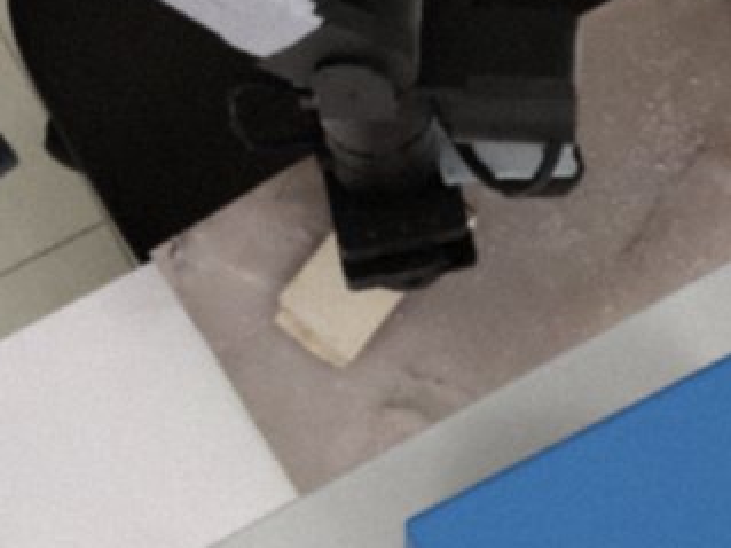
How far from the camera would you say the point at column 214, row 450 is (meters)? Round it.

It's roughly 1.5 m from the lens.

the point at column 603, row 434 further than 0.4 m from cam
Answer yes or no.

yes

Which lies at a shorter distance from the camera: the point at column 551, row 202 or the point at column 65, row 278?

The point at column 551, row 202 is in front.

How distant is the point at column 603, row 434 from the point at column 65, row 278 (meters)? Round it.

I get 1.6 m.

